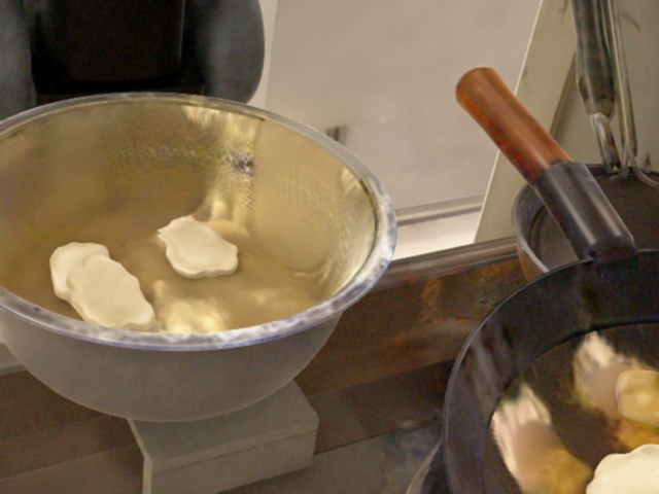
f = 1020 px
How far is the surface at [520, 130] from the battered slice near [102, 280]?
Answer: 12.2 in
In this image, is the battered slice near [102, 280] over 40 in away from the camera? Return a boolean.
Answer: false
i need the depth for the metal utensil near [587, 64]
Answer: 36.9 in
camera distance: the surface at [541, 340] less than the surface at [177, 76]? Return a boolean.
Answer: true
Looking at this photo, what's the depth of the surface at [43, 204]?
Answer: 29.4 in
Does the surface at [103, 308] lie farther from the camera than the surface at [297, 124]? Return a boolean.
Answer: false
